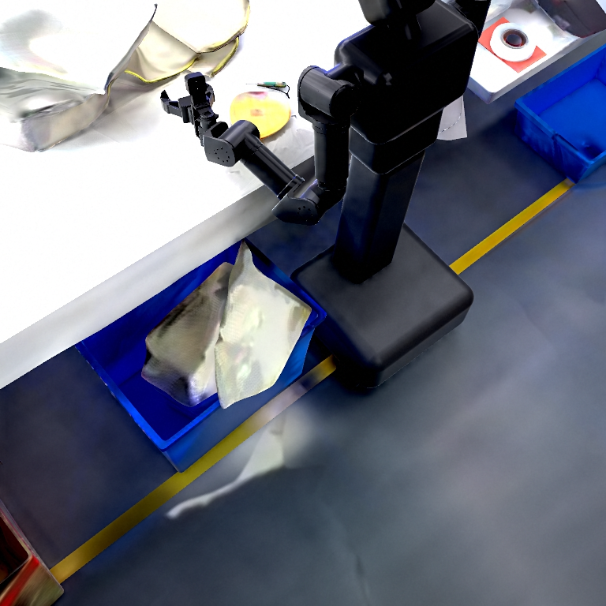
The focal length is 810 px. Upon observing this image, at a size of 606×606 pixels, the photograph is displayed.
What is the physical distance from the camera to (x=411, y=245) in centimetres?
276.0

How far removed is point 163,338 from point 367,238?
2.222 feet

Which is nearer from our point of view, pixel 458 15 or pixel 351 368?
pixel 458 15

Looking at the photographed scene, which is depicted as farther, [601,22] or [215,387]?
[601,22]

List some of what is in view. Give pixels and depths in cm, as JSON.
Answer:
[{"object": "white tape roll", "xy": [529, 47], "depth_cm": 260.1}]

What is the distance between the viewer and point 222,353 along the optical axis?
226.9 centimetres

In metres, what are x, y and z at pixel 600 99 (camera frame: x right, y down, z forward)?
(1.280, -0.879, 3.496)

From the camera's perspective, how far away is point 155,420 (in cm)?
264.7

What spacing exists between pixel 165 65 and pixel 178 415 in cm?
110.8

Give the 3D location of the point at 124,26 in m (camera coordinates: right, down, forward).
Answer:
(-0.483, -0.748, 2.195)

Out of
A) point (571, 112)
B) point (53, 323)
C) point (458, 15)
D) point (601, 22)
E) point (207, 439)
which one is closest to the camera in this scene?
point (458, 15)

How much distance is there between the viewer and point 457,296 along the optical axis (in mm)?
2673

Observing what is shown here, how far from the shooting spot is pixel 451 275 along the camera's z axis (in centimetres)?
271.1

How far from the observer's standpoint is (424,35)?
1891 mm

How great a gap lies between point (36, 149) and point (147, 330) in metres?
0.65

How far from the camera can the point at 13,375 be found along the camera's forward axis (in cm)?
213.2

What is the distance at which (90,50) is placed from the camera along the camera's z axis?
2.14m

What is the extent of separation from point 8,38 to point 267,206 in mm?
823
